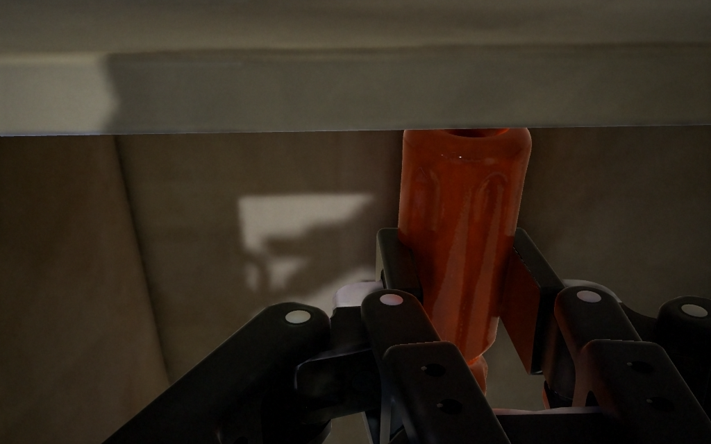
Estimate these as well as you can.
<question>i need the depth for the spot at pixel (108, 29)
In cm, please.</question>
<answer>About 7 cm</answer>
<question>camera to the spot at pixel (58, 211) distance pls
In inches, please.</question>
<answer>About 5 in</answer>
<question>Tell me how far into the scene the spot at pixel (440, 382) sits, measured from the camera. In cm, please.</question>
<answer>About 9 cm</answer>
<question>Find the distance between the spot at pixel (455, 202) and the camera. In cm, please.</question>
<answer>About 14 cm</answer>
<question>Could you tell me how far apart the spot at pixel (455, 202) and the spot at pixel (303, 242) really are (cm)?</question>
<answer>About 6 cm</answer>
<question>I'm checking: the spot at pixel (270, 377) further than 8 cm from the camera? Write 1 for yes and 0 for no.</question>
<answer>1</answer>
